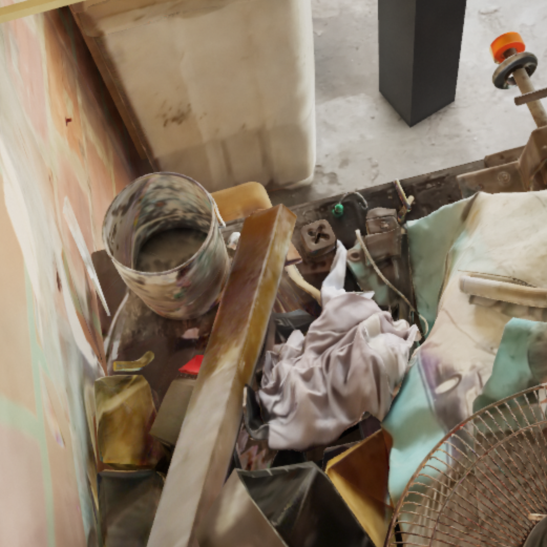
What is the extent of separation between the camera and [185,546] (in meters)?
1.06

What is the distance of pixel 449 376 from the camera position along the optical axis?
108.9cm

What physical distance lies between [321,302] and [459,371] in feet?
0.84

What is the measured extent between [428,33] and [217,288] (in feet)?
3.19

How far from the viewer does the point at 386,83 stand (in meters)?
2.31

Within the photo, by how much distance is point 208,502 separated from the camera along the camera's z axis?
1096 millimetres

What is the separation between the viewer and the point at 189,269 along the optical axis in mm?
1243

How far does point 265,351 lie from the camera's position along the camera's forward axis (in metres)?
1.24

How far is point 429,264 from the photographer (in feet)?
4.44

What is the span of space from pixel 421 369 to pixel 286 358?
184 mm

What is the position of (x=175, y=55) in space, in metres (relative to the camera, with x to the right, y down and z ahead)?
(-0.184, -0.411, 1.721)

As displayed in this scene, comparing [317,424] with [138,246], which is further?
[138,246]

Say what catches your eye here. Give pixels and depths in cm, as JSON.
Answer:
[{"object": "grey rag", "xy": [323, 394], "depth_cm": 112.6}, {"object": "long rectangular bar", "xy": [221, 425], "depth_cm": 113.1}, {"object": "rounded square block", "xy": [309, 235], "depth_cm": 138.4}, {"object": "beige cylinder", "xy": [546, 295], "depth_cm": 105.5}, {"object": "paint spattered can", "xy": [151, 243], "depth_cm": 142.0}]

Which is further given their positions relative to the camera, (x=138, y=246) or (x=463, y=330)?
(x=138, y=246)

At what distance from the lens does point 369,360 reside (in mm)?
1112

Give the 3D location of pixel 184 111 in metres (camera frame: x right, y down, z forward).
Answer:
(-0.184, -0.333, 1.884)

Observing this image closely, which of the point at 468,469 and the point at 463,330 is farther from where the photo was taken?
the point at 463,330

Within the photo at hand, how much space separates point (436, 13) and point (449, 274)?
3.045 ft
